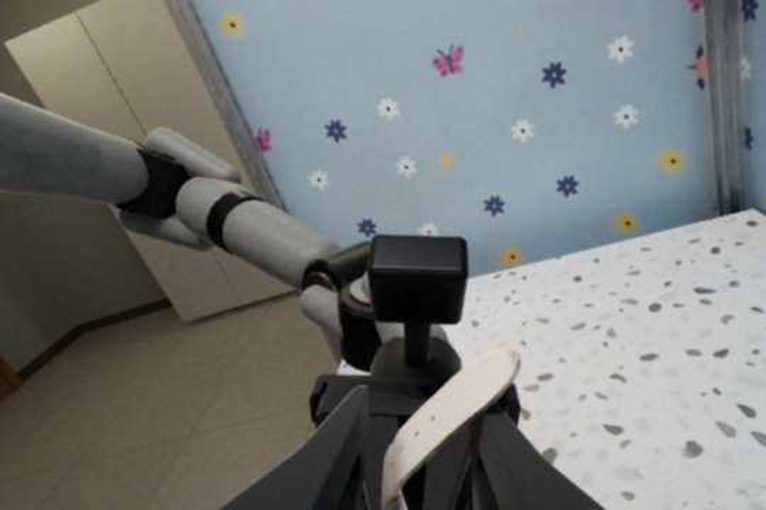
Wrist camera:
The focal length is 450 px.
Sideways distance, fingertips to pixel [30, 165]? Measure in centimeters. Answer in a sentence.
My estimate is 30.5 centimetres to the left.
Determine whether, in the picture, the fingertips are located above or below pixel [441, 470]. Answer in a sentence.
The fingertips appear above pixel [441, 470] in the picture.
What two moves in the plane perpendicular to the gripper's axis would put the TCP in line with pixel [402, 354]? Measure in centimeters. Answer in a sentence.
The gripper should go 1.2 centimetres to the left and 7.4 centimetres down.
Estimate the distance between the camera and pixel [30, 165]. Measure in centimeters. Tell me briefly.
35.0 centimetres from the camera.
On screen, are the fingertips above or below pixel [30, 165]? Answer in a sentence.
In the image, the fingertips are below pixel [30, 165].
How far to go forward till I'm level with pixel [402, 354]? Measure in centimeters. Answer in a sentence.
That'd be 12.0 centimetres.
